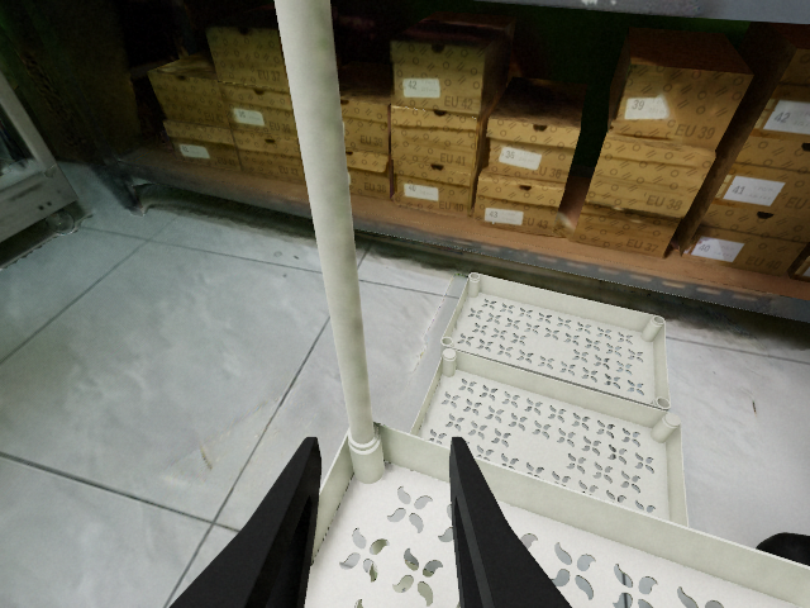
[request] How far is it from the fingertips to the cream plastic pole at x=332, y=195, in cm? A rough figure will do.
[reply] 9
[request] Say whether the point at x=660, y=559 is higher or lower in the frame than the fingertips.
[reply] lower
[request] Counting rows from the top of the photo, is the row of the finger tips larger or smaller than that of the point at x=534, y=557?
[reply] smaller
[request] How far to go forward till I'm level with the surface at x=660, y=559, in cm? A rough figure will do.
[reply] 4
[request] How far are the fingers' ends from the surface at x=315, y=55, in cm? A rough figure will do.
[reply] 11
